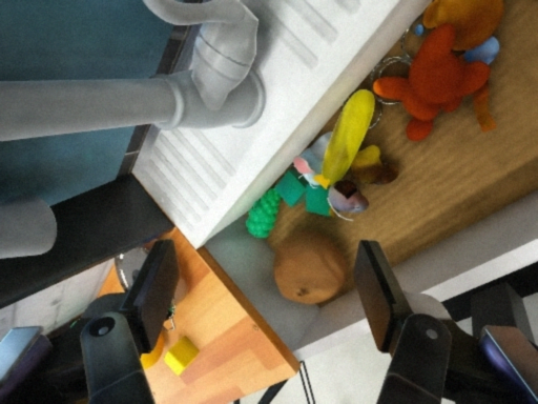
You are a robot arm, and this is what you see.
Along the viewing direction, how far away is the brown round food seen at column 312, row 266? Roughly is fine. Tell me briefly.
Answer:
It's roughly 12 in from the lens.
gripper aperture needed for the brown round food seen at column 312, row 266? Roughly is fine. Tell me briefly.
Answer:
3 in wide.
